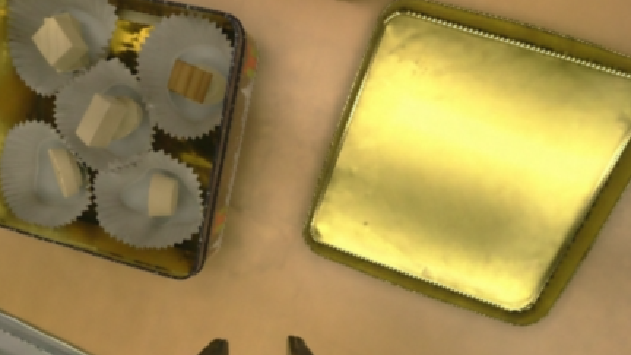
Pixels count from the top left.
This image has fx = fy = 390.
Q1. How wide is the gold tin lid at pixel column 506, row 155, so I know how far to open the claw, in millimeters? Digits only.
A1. 182

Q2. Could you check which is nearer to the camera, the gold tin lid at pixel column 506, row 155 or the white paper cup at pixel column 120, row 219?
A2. gold tin lid

